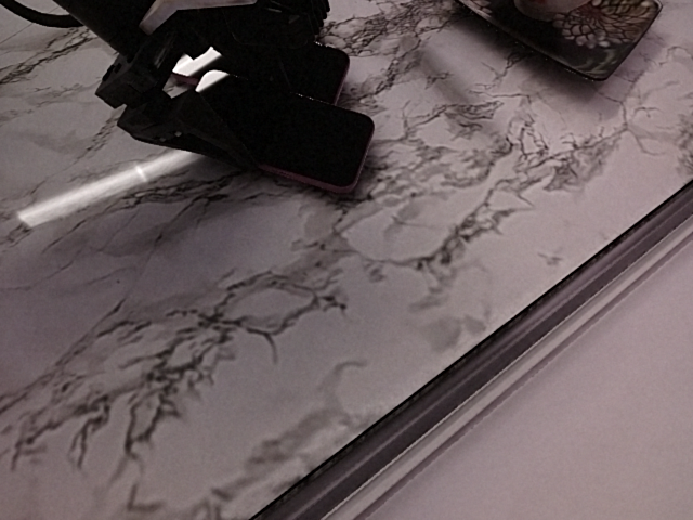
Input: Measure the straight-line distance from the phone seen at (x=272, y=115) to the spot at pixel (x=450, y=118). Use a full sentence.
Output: As the crow flies, the phone seen at (x=272, y=115) to the spot at pixel (x=450, y=118) is 6.3 inches.
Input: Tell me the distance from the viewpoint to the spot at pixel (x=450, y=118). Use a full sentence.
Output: Relative to the camera, the spot at pixel (x=450, y=118) sits at a depth of 13.5 inches.
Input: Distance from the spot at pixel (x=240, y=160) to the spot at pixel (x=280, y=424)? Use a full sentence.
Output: A straight line from the spot at pixel (x=280, y=424) to the spot at pixel (x=240, y=160) would be 7.1 inches long.
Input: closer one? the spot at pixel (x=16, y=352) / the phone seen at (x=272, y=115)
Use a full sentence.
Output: Of the spot at pixel (x=16, y=352) and the phone seen at (x=272, y=115), the one in front from the camera's view is the spot at pixel (x=16, y=352).
